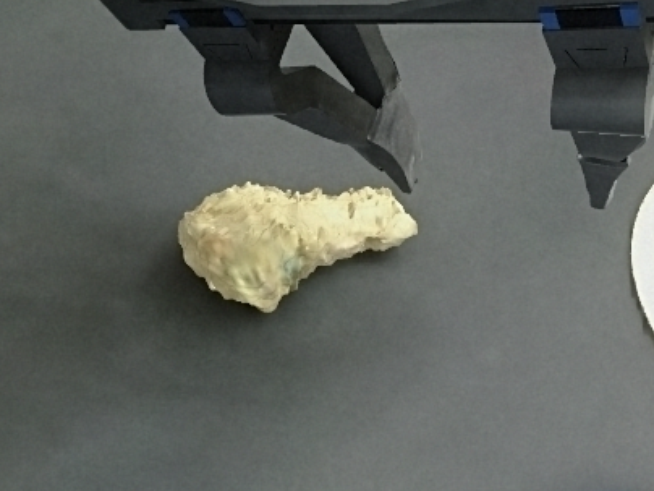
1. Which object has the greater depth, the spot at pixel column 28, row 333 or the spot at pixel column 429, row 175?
spot at pixel column 429, row 175
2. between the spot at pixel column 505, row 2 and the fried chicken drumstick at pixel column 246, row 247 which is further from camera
fried chicken drumstick at pixel column 246, row 247
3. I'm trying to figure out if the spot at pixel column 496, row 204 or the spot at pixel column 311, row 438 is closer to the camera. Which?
spot at pixel column 311, row 438
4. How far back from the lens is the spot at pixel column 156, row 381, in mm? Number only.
316
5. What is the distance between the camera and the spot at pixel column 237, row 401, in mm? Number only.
313
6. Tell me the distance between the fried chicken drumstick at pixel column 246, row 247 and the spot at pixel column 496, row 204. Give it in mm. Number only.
115
